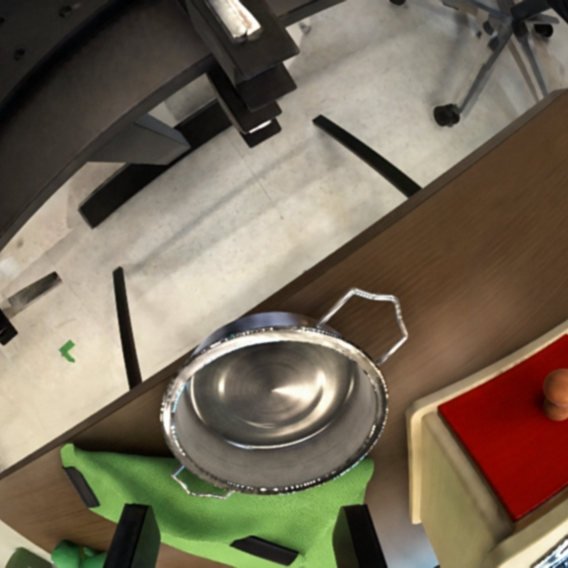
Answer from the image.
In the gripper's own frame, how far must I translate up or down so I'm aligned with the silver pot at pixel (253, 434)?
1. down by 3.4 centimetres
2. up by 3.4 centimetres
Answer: 1
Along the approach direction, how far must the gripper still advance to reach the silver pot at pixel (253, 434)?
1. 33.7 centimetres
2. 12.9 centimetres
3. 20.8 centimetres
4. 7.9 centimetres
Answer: 4
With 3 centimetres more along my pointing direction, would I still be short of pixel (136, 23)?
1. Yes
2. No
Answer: 1
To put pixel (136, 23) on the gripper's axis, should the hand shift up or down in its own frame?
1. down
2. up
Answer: 2
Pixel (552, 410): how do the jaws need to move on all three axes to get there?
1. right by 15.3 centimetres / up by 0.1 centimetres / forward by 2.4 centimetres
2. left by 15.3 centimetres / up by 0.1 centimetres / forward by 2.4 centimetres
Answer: 1
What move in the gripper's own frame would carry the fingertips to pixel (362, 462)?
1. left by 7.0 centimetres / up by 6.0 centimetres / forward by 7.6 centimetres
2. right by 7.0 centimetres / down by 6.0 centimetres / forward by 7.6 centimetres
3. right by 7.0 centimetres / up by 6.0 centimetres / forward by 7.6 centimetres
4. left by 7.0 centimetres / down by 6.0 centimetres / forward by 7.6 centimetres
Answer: 2
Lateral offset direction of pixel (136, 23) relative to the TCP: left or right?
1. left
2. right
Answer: 1
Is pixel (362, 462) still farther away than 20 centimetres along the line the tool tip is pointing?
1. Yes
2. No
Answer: 2
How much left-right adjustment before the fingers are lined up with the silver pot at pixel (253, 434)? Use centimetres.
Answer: Right by 0.4 centimetres
